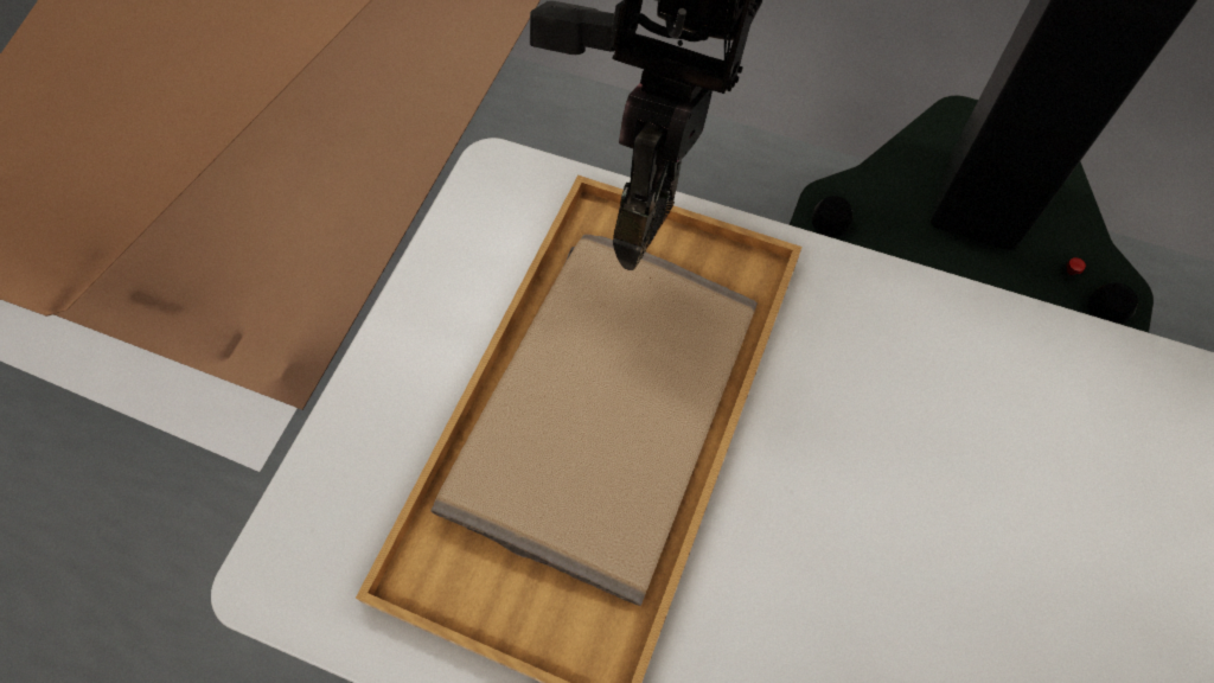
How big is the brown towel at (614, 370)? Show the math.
True span ≈ 33.6 cm
Edges: (534, 560), (662, 258)
Span in pixels = √((662 - 534)² + (560 - 258)²) = 328 px
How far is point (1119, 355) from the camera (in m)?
0.89
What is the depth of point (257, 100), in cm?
207.9
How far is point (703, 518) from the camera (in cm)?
82.5
